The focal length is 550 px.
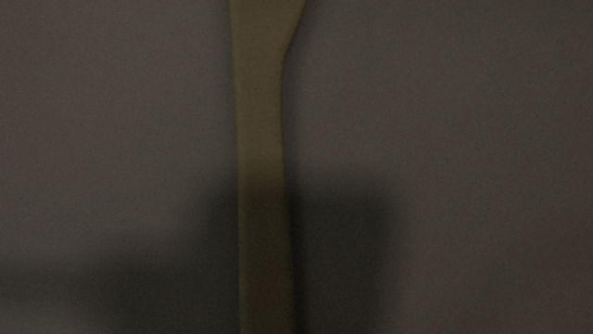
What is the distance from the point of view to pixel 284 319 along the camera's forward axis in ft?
0.41

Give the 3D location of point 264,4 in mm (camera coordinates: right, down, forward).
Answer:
(-6, -30, 100)

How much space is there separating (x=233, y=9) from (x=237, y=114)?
20 mm

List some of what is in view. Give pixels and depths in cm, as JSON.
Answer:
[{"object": "cream knife", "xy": [262, 155], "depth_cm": 11.0}]

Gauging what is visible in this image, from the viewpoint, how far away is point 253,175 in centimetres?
11.1

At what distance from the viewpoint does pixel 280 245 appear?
11.7 centimetres

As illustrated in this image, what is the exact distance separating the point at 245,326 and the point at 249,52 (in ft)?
0.20

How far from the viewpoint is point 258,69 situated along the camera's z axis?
0.341 ft

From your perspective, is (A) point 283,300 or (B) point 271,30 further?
(A) point 283,300

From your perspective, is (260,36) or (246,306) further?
(246,306)

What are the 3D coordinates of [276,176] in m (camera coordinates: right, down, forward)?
(-0.004, 0.002, 0.111)

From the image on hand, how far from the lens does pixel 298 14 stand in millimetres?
101

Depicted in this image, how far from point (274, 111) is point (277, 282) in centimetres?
3.8

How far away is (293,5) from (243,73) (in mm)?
16

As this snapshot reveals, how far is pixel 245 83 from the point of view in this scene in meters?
0.10

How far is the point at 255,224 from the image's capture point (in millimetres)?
115

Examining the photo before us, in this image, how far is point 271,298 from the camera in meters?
0.12
